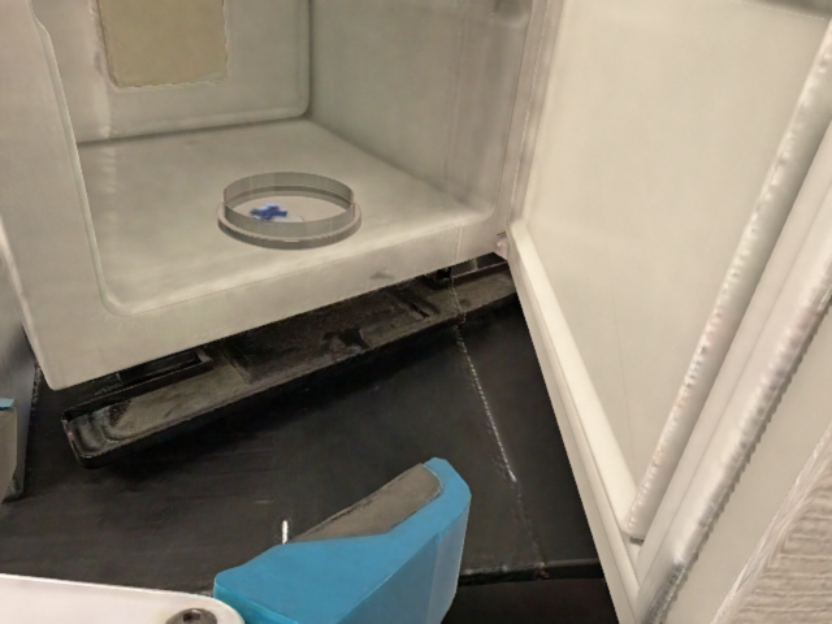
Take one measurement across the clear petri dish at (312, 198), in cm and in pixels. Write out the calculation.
True span: about 9.4 cm
Edge pixels: (215, 211), (361, 211)
Span in pixels = 361 - 215 = 146 px
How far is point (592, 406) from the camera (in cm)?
26.2
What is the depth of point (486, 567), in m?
0.28
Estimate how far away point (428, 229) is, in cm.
42.6
